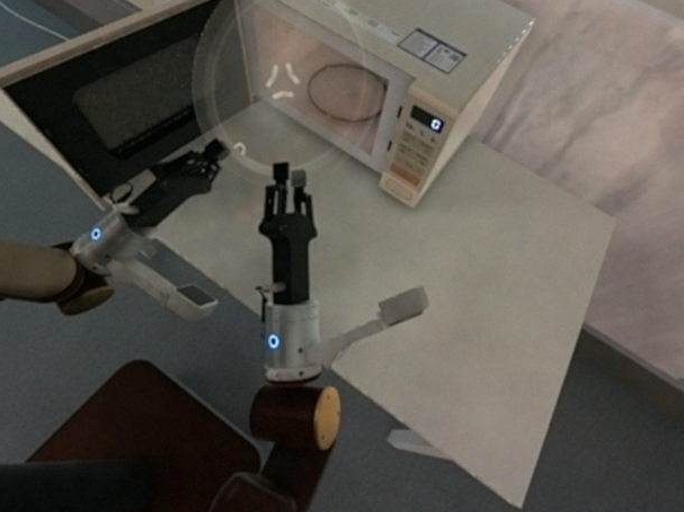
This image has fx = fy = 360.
how far apart the glass turntable near (269, 70) and the spot at pixel (285, 337) 30.2 cm
how far apart the spot at pixel (122, 89) and the spot at pixel (579, 441) 165.1 cm
how far apart the spot at pixel (452, 260) and the spot at pixel (463, 292) 6.3 cm
how far apart the spot at pixel (215, 198) and the spot at pixel (373, 466) 98.9 cm
Is the separation between the glass turntable near (269, 70) and the camera under 20 cm? Reply YES or NO. NO
Estimate depth: the spot at pixel (452, 260). 67.5 cm
Is the camera closer to the spot at pixel (122, 89) than to the spot at pixel (215, 198)? Reply YES or NO. YES
Report the depth value at the spot at pixel (285, 337). 38.5 cm
